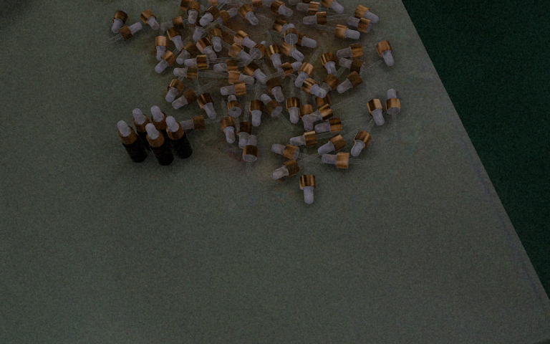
- What is the depth value of the point at column 230, row 101? (Unit: cm)
- 87.9 cm
- What is the depth value of the gold dropper @ column 233, row 110? (Unit: cm)
- 87.6 cm
- What is the depth value of the point at column 297, row 107? (Unit: cm)
- 86.7 cm
- What is the depth value of the point at column 164, row 122? (Unit: cm)
- 82.8 cm
